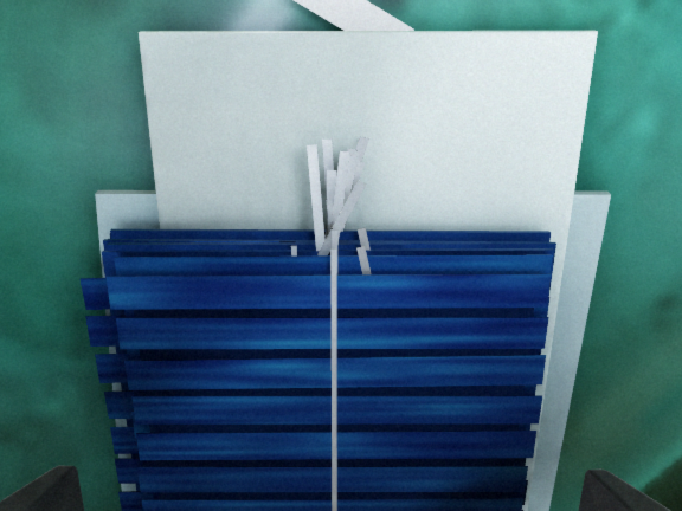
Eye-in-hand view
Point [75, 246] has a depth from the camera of 12.3 cm.
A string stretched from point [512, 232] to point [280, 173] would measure 3.7 cm.
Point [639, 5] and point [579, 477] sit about 8.9 cm from each other.
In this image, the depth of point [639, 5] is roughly 10.9 cm.
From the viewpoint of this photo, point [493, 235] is 11.5 cm away.
